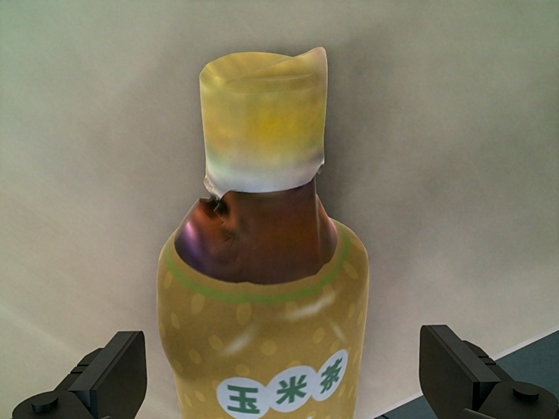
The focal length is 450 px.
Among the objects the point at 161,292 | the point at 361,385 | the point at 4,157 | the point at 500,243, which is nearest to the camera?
the point at 161,292

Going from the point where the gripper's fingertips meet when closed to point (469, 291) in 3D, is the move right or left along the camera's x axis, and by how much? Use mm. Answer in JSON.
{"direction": "right", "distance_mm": 80}

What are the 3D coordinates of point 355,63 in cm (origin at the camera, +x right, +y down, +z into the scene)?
(2.4, -4.6, 14.0)

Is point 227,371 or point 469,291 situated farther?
point 469,291

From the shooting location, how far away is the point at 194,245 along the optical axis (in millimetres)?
122

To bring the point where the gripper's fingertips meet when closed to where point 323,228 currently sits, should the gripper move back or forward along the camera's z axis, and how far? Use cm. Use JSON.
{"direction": "back", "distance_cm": 1.9}

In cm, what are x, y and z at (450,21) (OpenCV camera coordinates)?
(5.1, -5.6, 13.4)

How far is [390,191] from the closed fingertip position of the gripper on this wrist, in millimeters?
68

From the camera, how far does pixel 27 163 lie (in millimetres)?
157

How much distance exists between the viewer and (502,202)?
0.552 ft

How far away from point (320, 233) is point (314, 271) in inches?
0.46

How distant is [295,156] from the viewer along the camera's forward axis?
10.9 cm

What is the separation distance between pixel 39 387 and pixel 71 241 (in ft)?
0.313

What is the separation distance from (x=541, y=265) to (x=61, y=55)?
0.194 m

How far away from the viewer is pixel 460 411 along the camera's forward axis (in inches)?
4.31

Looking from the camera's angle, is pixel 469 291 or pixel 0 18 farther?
pixel 469 291

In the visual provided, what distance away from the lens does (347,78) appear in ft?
0.468

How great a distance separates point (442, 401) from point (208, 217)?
8.0 centimetres

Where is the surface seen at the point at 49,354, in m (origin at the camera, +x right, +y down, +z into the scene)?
(-0.107, 0.068, 0.209)

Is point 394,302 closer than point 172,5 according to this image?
No

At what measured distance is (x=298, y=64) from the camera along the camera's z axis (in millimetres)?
108

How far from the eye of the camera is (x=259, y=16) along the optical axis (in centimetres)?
13.3

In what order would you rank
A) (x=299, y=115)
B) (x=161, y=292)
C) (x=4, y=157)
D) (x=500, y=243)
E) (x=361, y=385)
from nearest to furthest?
(x=299, y=115) → (x=161, y=292) → (x=4, y=157) → (x=500, y=243) → (x=361, y=385)

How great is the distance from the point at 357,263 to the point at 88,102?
3.93 inches

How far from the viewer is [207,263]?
119mm

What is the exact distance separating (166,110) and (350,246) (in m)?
0.074

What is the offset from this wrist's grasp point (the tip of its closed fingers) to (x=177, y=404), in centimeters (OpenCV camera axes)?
(-5.3, 5.5, 8.4)
